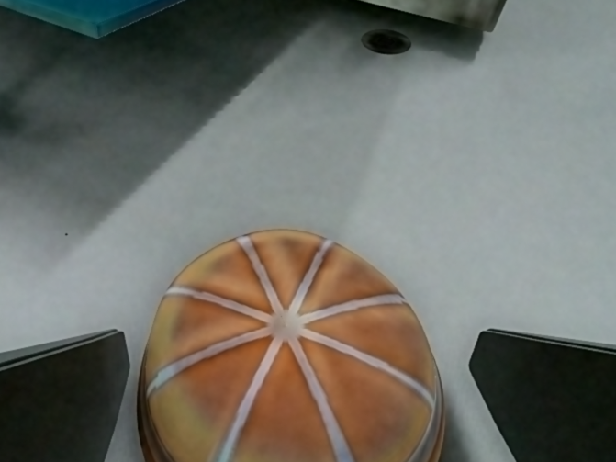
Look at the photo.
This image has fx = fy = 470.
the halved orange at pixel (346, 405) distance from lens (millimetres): 73
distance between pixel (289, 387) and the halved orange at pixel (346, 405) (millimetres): 9
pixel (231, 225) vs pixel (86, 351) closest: pixel (86, 351)
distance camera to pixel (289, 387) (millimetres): 74
